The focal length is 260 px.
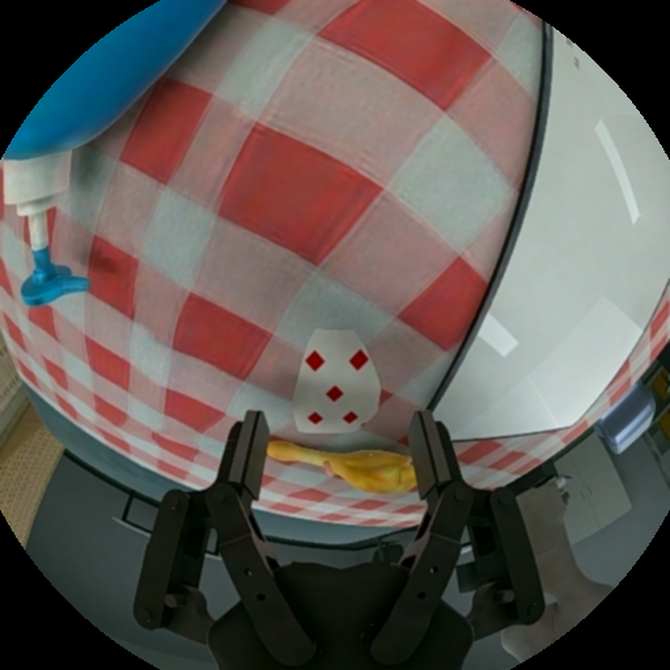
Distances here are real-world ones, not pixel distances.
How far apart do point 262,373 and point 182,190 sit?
0.337 feet

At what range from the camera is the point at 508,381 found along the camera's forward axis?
0.144m

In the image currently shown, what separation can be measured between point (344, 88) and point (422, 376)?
0.145m

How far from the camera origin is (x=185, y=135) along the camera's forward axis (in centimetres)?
6.9

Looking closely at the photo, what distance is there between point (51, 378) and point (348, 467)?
325mm

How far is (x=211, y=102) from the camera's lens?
2.45 inches

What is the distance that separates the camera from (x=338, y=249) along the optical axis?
10.1 centimetres

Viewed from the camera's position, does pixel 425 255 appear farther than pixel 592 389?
No

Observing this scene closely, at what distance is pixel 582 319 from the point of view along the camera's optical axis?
0.115 m

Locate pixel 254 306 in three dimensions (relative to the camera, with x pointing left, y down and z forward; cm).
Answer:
(3.7, -1.3, 11.6)

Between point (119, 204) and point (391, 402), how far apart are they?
0.187 metres

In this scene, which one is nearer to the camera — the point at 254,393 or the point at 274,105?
the point at 274,105

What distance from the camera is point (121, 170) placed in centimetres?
7.2

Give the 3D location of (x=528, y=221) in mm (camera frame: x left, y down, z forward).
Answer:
(-85, -50, 85)

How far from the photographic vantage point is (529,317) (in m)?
0.114

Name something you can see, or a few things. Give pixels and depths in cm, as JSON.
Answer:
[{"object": "rectangular card", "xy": [339, 365], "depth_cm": 13.6}, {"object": "yellow rubber chicken", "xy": [359, 466], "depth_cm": 16.7}]

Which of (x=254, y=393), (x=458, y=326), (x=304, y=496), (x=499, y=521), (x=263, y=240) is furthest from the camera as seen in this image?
(x=304, y=496)

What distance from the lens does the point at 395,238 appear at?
98 millimetres
